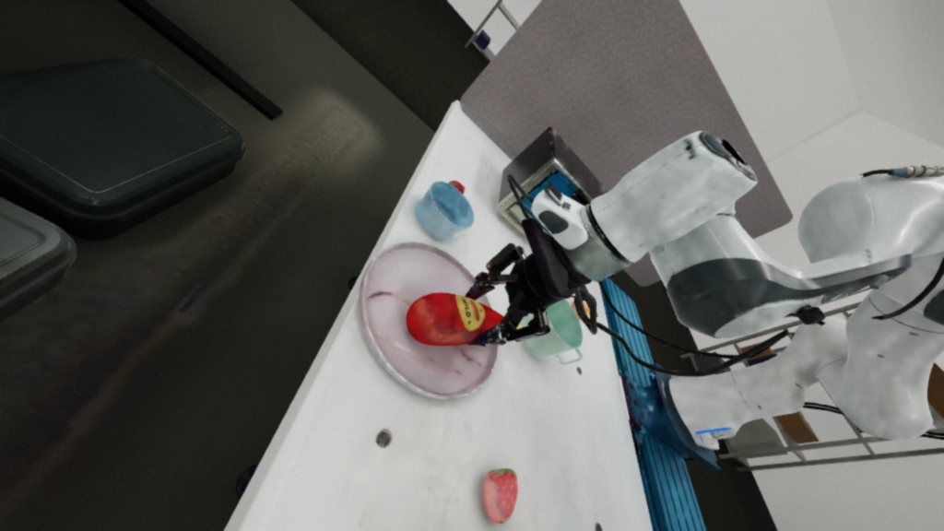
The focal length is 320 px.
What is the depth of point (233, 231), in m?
0.948
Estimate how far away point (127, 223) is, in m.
0.741
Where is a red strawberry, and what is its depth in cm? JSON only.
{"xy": [500, 508], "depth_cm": 40.9}
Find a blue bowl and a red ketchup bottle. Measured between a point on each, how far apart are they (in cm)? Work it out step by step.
Blue bowl: pixel (450, 217), depth ~ 70.6 cm
Red ketchup bottle: pixel (462, 323), depth ~ 46.0 cm
Offset across the image ~ 19.3 cm
Depth offset = 70.6 - 46.0 = 24.6 cm
Straight-line distance = sqrt(offset across the image**2 + depth offset**2) = sqrt(19.3**2 + 24.6**2) = 31.3 cm
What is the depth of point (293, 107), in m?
1.361
